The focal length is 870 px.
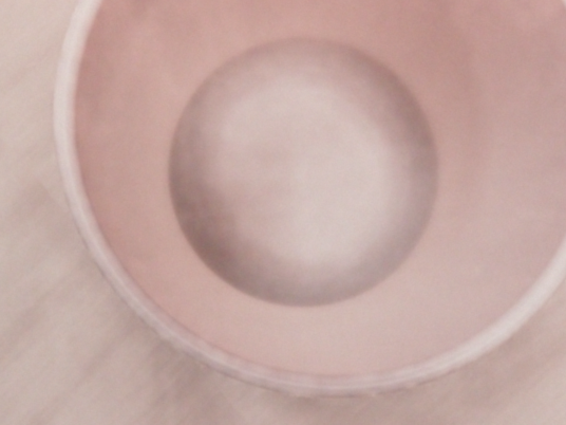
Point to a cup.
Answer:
(414,45)

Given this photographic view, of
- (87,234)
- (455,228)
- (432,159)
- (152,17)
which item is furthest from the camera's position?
(432,159)

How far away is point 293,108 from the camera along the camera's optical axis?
0.210 meters

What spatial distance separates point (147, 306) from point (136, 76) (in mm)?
50

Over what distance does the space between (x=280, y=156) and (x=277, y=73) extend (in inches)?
0.79

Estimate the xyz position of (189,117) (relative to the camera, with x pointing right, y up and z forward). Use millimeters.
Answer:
(-22, 22, 203)

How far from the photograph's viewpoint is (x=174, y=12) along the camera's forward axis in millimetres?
147

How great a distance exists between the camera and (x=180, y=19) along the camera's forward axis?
0.153 meters

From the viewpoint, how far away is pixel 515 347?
0.706 feet

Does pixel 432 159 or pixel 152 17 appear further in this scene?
pixel 432 159

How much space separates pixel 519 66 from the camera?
14.0cm

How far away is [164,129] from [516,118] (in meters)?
0.076

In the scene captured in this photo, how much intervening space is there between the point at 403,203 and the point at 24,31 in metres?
0.103

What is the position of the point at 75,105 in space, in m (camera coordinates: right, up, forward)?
(-0.028, 0.014, 0.115)

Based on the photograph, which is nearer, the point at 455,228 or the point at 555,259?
the point at 555,259

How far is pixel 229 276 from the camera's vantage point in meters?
0.202

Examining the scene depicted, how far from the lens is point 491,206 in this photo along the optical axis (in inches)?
6.11

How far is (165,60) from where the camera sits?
0.162 meters
